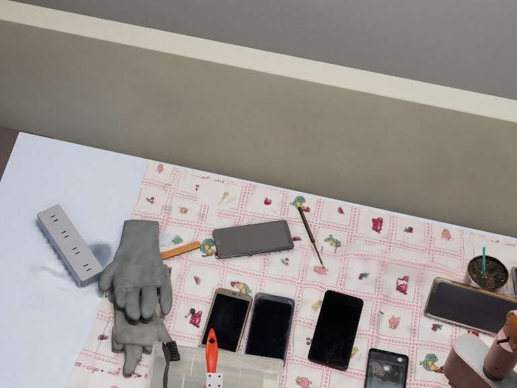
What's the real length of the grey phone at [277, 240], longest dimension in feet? Approx. 0.5 ft
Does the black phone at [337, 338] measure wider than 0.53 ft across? No
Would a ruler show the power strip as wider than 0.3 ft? No
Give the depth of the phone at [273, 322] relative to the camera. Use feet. Approx. 6.6 ft
